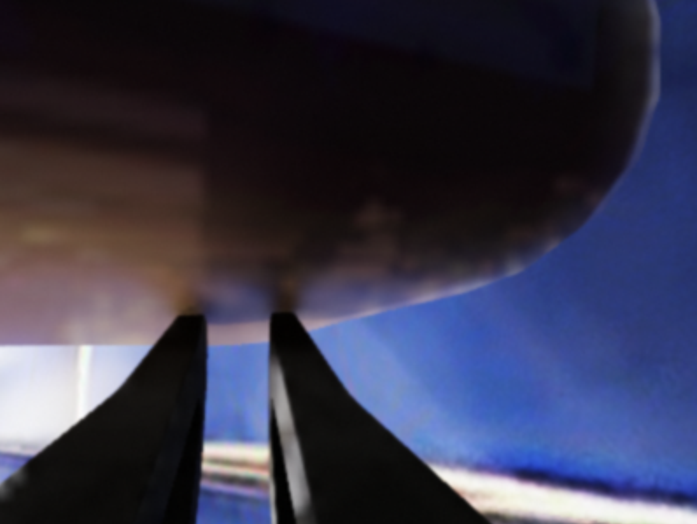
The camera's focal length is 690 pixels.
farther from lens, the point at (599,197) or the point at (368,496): point at (599,197)
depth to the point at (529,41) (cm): 7.2
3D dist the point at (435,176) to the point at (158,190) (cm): 2.8
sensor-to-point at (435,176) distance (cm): 7.2
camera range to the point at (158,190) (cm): 6.1
